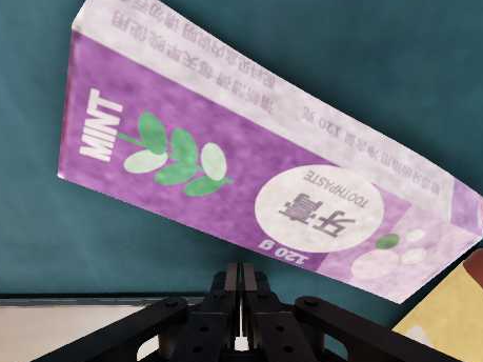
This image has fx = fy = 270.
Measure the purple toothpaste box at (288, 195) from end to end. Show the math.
Physical span ≈ 18.0 cm
Edges: (68, 62), (429, 280)
Apparent span = √((429 − 68)² + (280 − 62)²) = 422 px
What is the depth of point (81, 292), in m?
0.174
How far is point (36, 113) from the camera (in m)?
0.114
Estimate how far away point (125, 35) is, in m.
0.082
